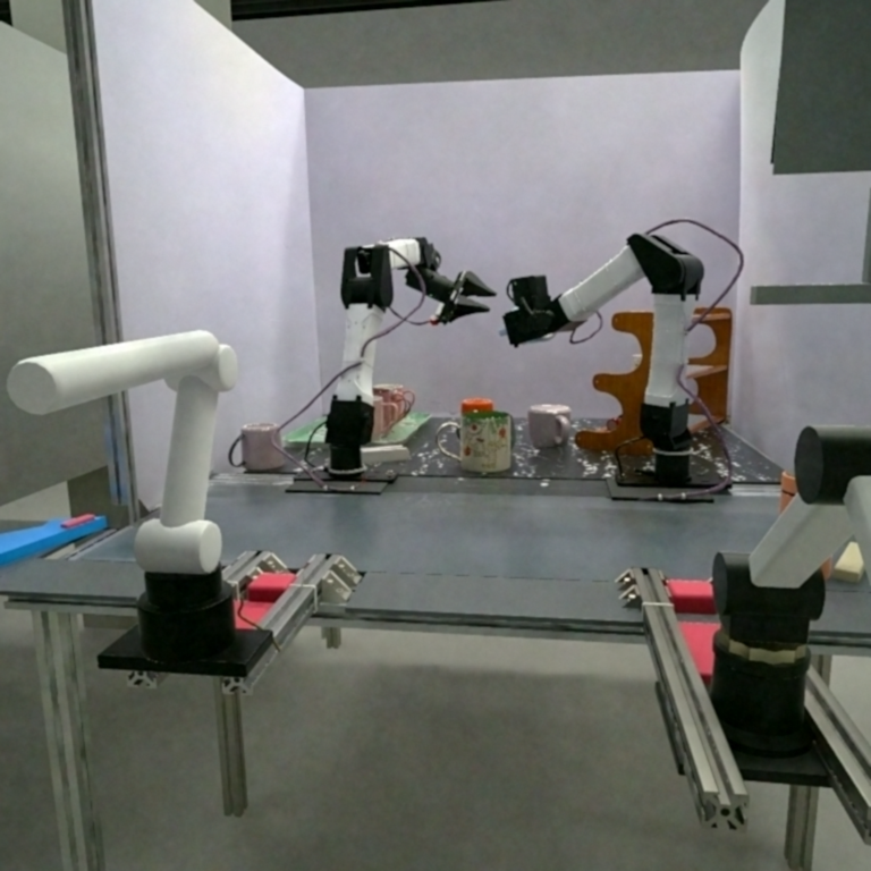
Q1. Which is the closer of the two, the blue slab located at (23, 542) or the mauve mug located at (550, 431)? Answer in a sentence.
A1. In this photo, of the blue slab located at (23, 542) and the mauve mug located at (550, 431), the one closer to the camera is the blue slab.

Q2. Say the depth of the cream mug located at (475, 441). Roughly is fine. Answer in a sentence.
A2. The scene depth at the cream mug located at (475, 441) is 143 cm.

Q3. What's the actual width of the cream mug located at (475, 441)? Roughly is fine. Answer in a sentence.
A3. Side to side, the width of the cream mug located at (475, 441) is about 15 cm.

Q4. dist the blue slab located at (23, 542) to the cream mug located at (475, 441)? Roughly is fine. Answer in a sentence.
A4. The actual distance between the blue slab located at (23, 542) and the cream mug located at (475, 441) is close to 80 cm.

